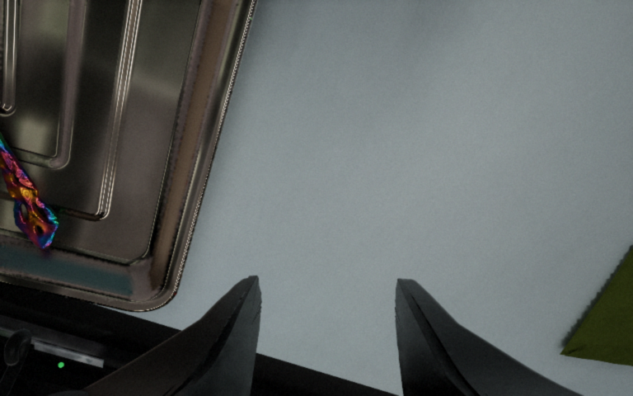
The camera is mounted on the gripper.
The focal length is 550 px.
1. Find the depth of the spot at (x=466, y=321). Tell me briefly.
Maybe 31.3 centimeters.
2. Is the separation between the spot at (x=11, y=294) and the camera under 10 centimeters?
no
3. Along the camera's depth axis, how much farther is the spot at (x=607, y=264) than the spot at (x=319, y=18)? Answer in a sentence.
My estimate is 7.3 centimeters.
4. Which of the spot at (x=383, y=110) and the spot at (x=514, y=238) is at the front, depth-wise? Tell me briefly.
Closer: the spot at (x=383, y=110)
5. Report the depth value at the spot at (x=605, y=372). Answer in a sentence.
Its depth is about 34.0 centimeters.
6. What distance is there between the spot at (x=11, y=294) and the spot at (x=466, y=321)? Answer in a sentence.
I get 26.7 centimeters.
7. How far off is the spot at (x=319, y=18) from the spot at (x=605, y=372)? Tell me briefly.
Somewhere around 28.1 centimeters.
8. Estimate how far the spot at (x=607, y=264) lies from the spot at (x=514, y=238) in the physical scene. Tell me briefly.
Somewhere around 5.6 centimeters.
